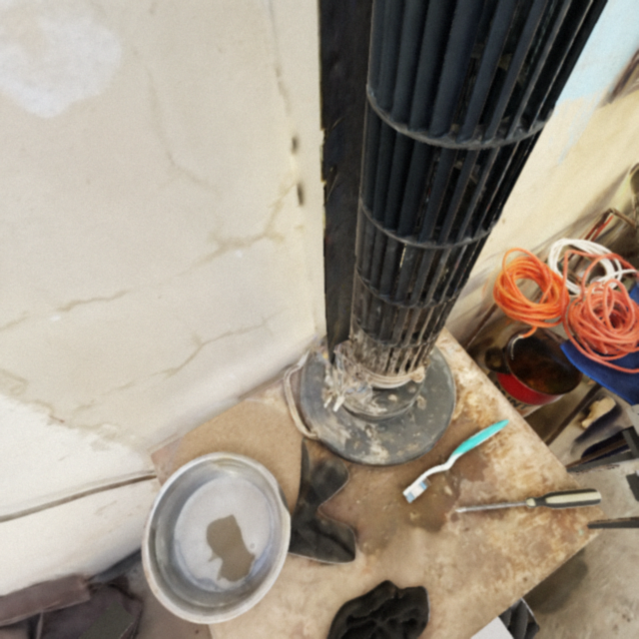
When the red-orange cord coil seen at (580,318) and the metal bowl are compared by distance to the camera, the closer is the metal bowl.
The real width of the metal bowl is about 18.7 cm.
The black rag seen at (312,531) has a depth from the camera of 50.4 cm.
